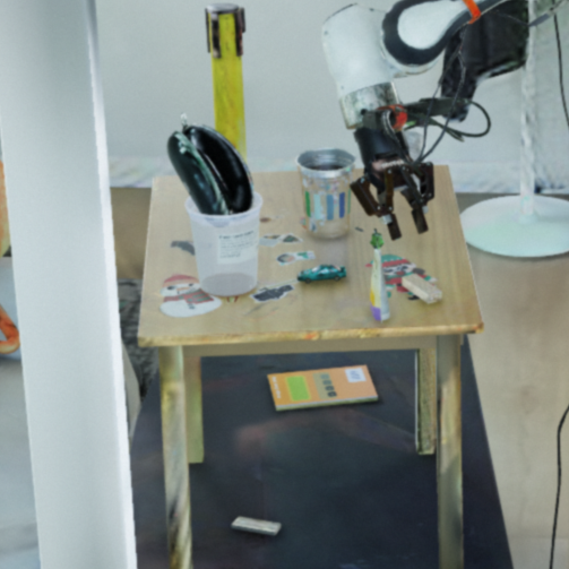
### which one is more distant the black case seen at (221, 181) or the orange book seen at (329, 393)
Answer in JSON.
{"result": "orange book"}

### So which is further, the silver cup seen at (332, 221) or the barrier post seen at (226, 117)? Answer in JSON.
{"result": "barrier post"}

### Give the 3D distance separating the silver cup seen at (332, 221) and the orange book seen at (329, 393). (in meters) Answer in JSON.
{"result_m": 0.73}

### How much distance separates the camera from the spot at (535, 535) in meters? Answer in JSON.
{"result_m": 4.37}

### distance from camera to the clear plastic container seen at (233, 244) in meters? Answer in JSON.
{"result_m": 3.21}

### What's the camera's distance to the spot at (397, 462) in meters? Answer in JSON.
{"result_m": 3.86}

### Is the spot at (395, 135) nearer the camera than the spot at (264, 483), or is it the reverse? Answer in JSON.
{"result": "spot at (395, 135)"}

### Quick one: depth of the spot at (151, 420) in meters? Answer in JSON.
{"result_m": 4.03}

